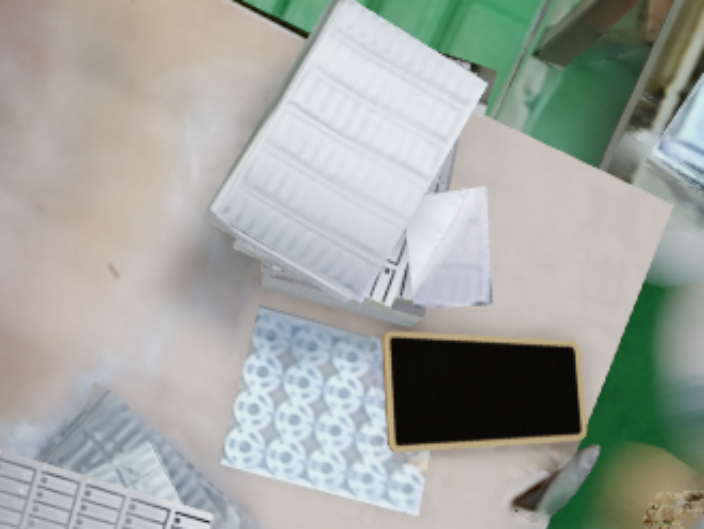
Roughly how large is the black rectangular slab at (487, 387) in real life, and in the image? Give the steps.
Physical size: about 15.7 cm
Endpoints: (385, 393), (581, 382)
Apparent size = sqrt((581 - 385)^2 + (393 - 382)^2) = 196 px
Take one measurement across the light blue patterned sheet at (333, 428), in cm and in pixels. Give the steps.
Physical size: about 12.5 cm
Endpoints: (317, 490), (358, 332)
Apparent size = sqrt((358 - 317)^2 + (490 - 332)^2) = 163 px
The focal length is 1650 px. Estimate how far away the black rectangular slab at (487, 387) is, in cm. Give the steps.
Distance from the camera = focal length * physical size / apparent size = 1650 * 15.7 / 196 = 132.2 cm
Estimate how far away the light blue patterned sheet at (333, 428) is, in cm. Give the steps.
Distance from the camera = focal length * physical size / apparent size = 1650 * 12.5 / 163 = 126.5 cm
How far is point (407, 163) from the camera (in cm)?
118.2
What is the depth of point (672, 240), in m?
1.377
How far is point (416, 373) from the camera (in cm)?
125.1
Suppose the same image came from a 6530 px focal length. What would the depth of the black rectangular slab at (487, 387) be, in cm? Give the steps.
Distance from the camera = focal length * physical size / apparent size = 6530 * 15.7 / 196 = 523.1 cm
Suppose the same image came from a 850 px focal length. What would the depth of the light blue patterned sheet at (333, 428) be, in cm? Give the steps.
Distance from the camera = focal length * physical size / apparent size = 850 * 12.5 / 163 = 65.2 cm
